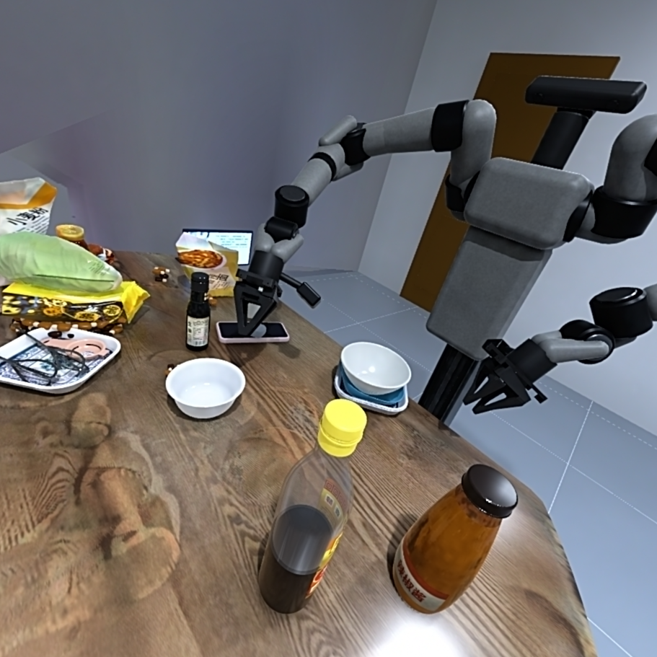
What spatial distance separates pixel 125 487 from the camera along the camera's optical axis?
0.40 metres

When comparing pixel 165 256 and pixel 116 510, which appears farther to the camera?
pixel 165 256

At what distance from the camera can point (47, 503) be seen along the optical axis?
0.37 m

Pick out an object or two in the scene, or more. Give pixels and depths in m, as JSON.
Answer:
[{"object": "dark sauce bottle", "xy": [194, 332], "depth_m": 0.631}, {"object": "green snack bag", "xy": [27, 264], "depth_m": 0.566}, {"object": "orange-brown sauce bottle", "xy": [447, 570], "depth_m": 0.308}, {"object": "vinegar bottle", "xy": [306, 503], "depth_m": 0.247}, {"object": "white bowl", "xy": [191, 382], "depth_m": 0.556}, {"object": "yellow snack bag", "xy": [61, 304], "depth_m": 0.589}]

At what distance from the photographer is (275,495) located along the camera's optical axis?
433mm

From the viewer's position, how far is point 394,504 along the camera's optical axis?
462 mm

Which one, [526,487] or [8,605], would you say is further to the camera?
[526,487]

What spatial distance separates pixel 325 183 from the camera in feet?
2.23

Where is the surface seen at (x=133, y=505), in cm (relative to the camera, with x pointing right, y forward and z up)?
(-23.2, 38.4, -21.1)

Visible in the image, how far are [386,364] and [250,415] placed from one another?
302 millimetres

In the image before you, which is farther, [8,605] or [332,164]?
[332,164]

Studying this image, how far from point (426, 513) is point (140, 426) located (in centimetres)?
41.1

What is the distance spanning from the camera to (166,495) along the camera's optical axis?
40.2 cm

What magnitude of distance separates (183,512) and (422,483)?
1.135 feet

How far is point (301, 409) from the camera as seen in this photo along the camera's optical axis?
1.922ft

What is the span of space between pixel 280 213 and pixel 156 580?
0.55 meters

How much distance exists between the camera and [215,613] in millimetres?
315

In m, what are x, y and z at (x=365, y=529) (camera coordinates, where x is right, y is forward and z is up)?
(0.049, 0.420, -0.267)
